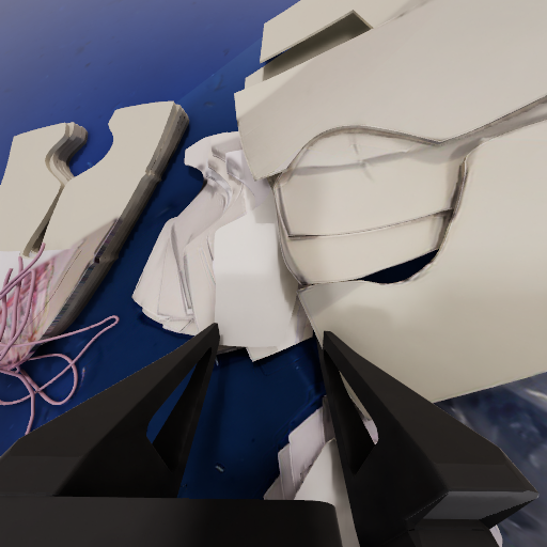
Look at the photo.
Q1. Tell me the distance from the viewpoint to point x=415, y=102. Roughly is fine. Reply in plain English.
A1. Estimated at 10 cm.

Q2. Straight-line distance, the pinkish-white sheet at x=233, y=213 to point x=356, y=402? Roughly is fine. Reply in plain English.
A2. Just about 16 cm.

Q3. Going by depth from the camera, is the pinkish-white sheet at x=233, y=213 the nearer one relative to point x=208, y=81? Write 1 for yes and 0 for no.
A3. 1

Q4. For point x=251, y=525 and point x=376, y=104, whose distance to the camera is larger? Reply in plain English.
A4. Point x=376, y=104, I'd say.

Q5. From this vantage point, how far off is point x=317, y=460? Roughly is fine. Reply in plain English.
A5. Roughly 9 cm from the viewpoint.

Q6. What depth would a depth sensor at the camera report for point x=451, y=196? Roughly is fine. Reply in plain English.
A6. About 9 cm.

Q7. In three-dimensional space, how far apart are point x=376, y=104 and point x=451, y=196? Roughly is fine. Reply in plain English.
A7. My estimate is 8 cm.

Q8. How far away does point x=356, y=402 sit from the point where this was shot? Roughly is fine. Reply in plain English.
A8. 10 cm from the camera.

